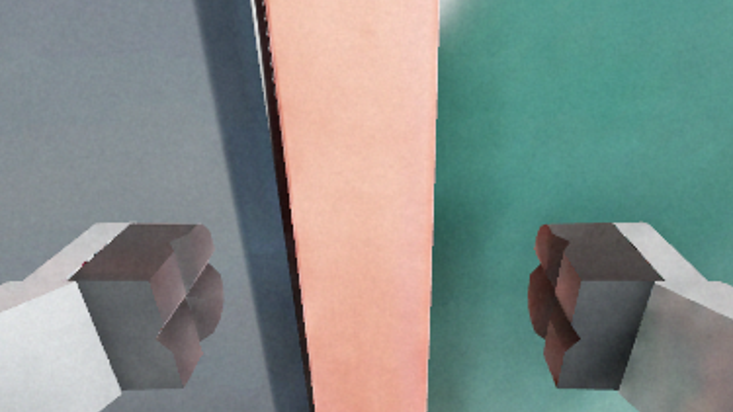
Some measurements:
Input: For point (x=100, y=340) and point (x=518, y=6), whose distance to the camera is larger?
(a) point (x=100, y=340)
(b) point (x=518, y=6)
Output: b
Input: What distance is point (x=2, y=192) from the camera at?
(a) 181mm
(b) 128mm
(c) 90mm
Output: c
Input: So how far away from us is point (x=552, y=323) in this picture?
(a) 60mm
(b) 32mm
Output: a
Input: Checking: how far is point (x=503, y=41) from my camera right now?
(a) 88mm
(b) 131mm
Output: a
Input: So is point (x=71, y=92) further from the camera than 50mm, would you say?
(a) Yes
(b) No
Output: a
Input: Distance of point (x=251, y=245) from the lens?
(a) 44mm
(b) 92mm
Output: b
